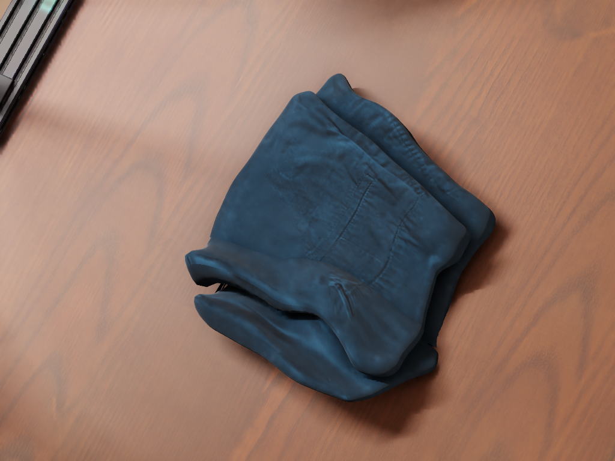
Question: What distance is the dark blue folded garment @ (x=341, y=240) from the camera at, in metres? Just the number.
Answer: 1.79

Question: Is the separation between the spot at (x=445, y=228) and the camera under 0.71 m? (Y/N)
Answer: N

Question: The dark blue folded garment @ (x=341, y=240) to the spot at (x=29, y=72), how far, in metres? Just the number.
Answer: 0.40

Question: Where along the depth axis is the spot at (x=234, y=122), counting from the camera, in metres? Just the number.
Answer: 1.89

Question: distance camera the spot at (x=29, y=72)
Use metres. Just the number.
Answer: 1.92

Question: How far apart, point to point, are the spot at (x=234, y=122) and the spot at (x=131, y=455), in metres? Just the number.
Answer: 0.37

Question: The spot at (x=149, y=116) — depth, in metres? Just the number.
Answer: 1.90

Question: Where along the depth axis is the spot at (x=131, y=455), counting from the camera, in metres? Just the number.
Answer: 1.82

